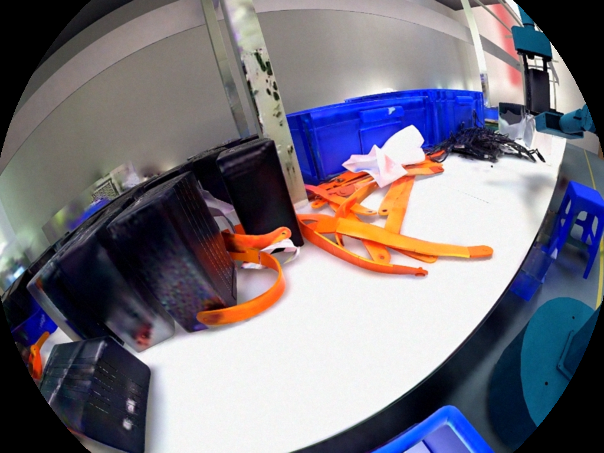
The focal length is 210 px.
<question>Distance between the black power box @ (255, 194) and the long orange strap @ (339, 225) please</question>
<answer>10.6 cm</answer>
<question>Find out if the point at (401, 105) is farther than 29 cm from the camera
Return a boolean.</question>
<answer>true</answer>
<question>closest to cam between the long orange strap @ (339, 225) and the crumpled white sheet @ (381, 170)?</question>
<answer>the long orange strap</answer>
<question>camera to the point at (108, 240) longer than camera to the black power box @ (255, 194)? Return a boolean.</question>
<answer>false</answer>
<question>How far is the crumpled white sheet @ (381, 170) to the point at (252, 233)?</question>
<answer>23.4 cm</answer>
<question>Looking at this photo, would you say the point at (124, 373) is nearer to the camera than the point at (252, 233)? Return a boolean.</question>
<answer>true</answer>
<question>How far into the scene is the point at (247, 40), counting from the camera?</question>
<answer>23.5 cm</answer>
